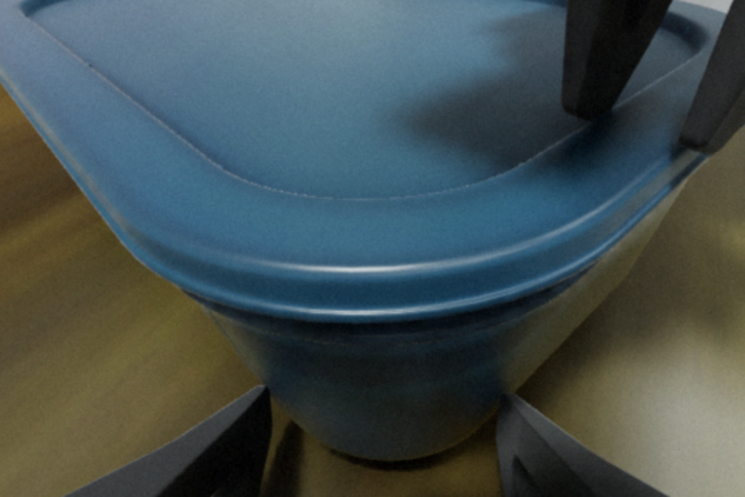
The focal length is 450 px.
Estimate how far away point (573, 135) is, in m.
0.08
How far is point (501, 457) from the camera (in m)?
0.11
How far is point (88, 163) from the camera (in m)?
0.07
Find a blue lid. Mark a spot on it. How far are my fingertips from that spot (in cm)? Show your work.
Where the fingertips would meet: pixel (385, 410), depth: about 11.2 cm
Blue lid: pixel (237, 78), depth: about 11.1 cm
Ahead = object depth - fingertip depth = 11.1 - 11.2 = -0.1 cm
Right of the fingertips: about -3.6 cm
Down from the fingertips: about -8.2 cm
Distance = sqrt(ahead^2 + right^2 + down^2) = sqrt((-0.1)^2 + (-3.6)^2 + (-8.2)^2) = 9.0 cm
